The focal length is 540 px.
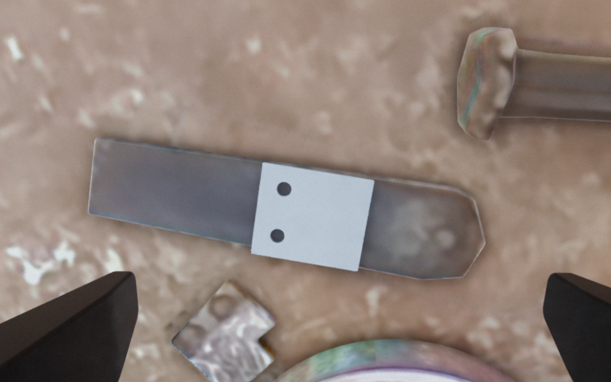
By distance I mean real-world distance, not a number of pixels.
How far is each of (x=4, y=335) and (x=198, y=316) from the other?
146 millimetres

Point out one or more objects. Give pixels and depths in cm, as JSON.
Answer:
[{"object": "flat grey metal bar", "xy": [161, 186], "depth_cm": 20.9}, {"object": "metal rod", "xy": [561, 87], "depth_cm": 16.8}, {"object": "small square plate", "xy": [325, 225], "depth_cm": 20.5}]

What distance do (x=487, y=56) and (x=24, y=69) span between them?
170 mm

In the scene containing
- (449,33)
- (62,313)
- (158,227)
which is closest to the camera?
(62,313)

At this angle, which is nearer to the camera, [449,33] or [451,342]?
[449,33]

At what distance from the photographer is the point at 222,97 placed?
8.05 inches

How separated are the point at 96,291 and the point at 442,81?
0.146 metres

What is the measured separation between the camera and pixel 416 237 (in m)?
0.206

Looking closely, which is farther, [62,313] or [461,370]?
[461,370]

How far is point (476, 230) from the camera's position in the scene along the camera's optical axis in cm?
20.3

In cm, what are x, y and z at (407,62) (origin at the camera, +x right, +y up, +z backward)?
(3.7, 4.7, -19.6)

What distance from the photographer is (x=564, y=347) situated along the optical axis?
106 millimetres

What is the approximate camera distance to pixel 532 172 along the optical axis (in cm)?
20.2

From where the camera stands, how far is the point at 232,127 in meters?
0.207

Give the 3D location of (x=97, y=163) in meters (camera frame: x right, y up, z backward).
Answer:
(-0.081, 0.011, -0.209)

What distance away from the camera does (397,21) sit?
0.634ft

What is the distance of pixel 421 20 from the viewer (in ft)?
0.632
